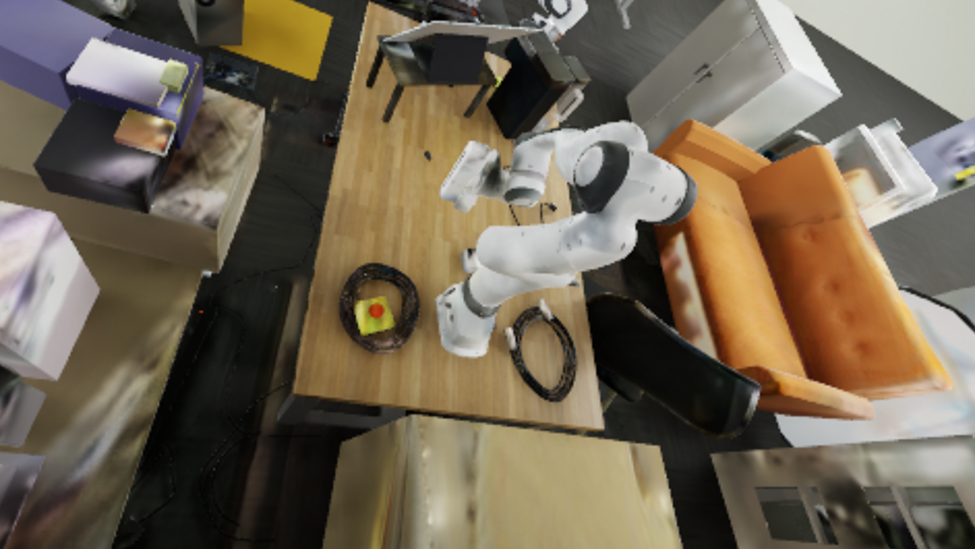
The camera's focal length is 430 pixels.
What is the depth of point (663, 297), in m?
2.828
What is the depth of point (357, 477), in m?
1.258
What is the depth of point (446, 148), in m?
1.565
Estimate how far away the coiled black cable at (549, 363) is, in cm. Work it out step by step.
Physical size ≈ 26.1 cm
Opposite edges: (519, 317), (568, 391)
Apparent size = √((568 - 519)² + (391 - 317)²) = 89 px
Distance = focal length · physical size / apparent size = 430 · 26.1 / 89 = 126.1 cm
